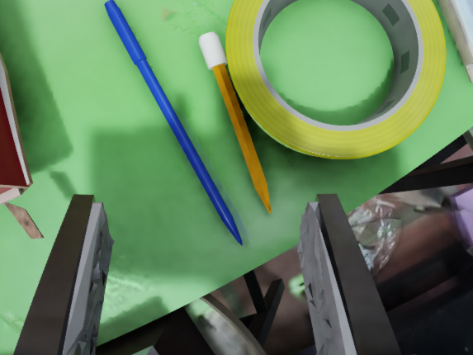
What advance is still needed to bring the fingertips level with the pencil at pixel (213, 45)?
around 0.156 m
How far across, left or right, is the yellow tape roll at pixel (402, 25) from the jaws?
right 0.104 m
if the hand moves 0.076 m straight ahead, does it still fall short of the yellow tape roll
yep
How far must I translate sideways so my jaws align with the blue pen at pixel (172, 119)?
left 0.016 m
